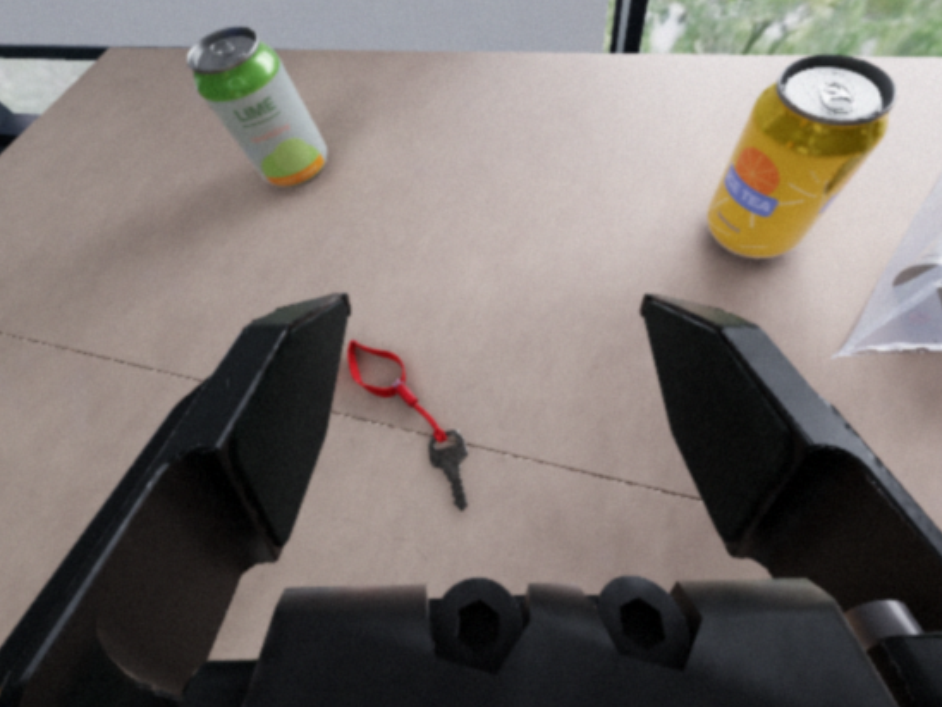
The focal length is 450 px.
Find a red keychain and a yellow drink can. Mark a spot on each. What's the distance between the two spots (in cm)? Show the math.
Red keychain: at (444, 456), depth: about 27.8 cm
Yellow drink can: at (765, 195), depth: about 26.5 cm
Offset in the image plane: about 25.0 cm
Depth offset = 27.8 - 26.5 = 1.3 cm
Distance = sqrt(offset in the image plane^2 + depth offset^2) = sqrt(25.0^2 + 1.3^2) = 25.0 cm
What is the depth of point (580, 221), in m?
0.355
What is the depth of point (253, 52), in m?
0.322
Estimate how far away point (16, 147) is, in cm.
50.6
